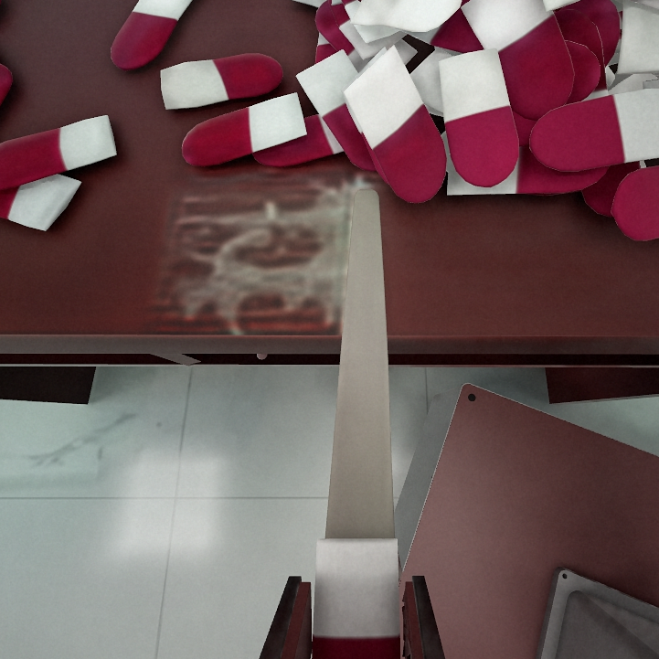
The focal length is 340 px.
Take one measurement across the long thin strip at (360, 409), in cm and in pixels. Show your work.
Actual size ≈ 12.1 cm
Endpoints: (360, 190), (360, 538)
Size in the image = 538 - 190 = 348 px
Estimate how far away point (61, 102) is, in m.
0.146
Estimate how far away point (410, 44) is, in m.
0.156
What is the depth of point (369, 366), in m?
0.115
